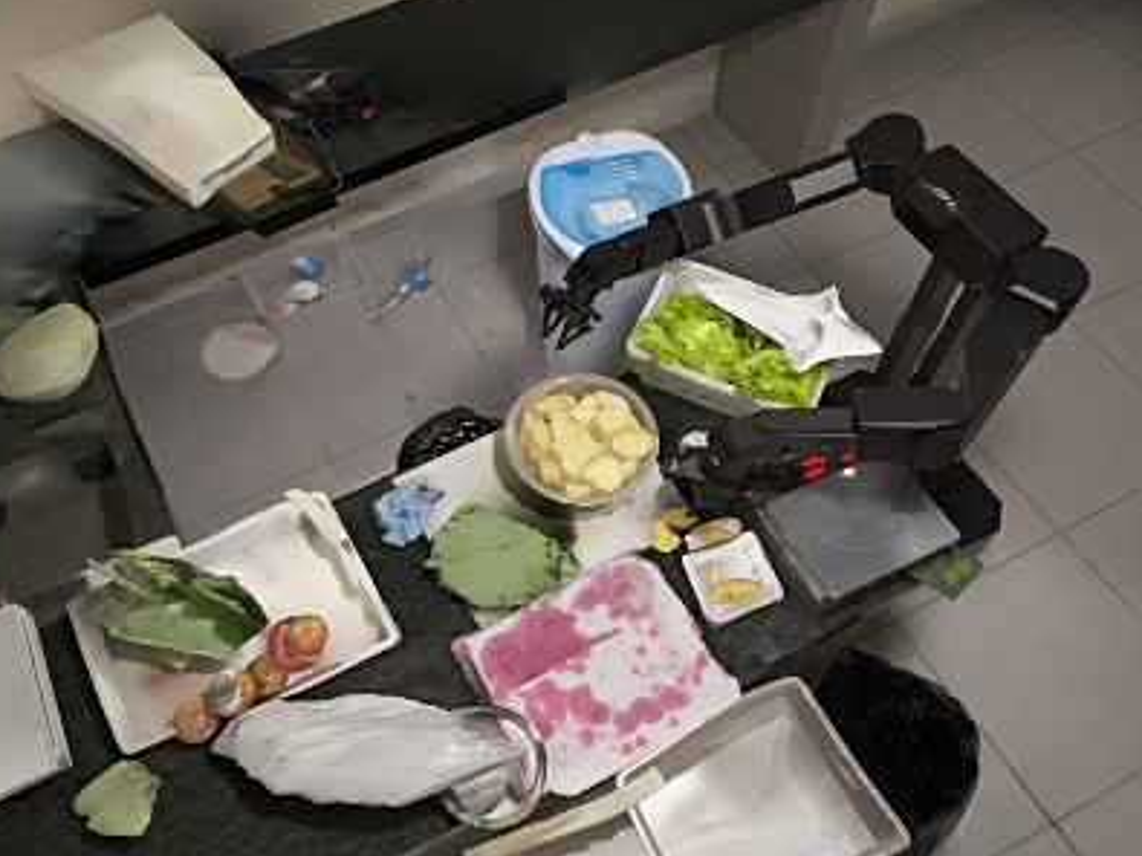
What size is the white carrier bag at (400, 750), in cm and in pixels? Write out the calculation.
Real size ≈ 55.2 cm
Edge pixels: (211, 750), (531, 750)
Apparent size = 531 − 211 = 320 px
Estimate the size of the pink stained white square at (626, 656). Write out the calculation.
Real size ≈ 35.9 cm
Edge pixels: (523, 714), (693, 619)
Apparent size = √((693 − 523)² + (714 − 619)²) = 195 px
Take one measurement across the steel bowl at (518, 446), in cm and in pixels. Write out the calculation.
Real size ≈ 30.4 cm
Edge pixels: (503, 439), (658, 439)
Apparent size = 658 − 503 = 155 px
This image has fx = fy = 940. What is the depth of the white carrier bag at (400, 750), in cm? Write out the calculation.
Distance = focal length × real size ÷ apparent size = 940 × 55.2 ÷ 320 = 162.2 cm
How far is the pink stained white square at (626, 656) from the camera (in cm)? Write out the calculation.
Distance = focal length × real size ÷ apparent size = 940 × 35.9 ÷ 195 = 173.1 cm
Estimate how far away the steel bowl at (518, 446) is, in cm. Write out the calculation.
Distance = focal length × real size ÷ apparent size = 940 × 30.4 ÷ 155 = 184.4 cm
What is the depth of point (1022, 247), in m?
1.620
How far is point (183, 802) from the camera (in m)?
1.639
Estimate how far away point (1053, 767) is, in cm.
243.7
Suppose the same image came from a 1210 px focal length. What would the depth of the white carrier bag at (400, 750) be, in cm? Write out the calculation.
Distance = focal length × real size ÷ apparent size = 1210 × 55.2 ÷ 320 = 208.7 cm
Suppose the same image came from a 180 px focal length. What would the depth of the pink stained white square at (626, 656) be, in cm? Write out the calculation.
Distance = focal length × real size ÷ apparent size = 180 × 35.9 ÷ 195 = 33.1 cm
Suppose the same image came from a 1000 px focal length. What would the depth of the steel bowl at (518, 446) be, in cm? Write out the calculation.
Distance = focal length × real size ÷ apparent size = 1000 × 30.4 ÷ 155 = 196.1 cm
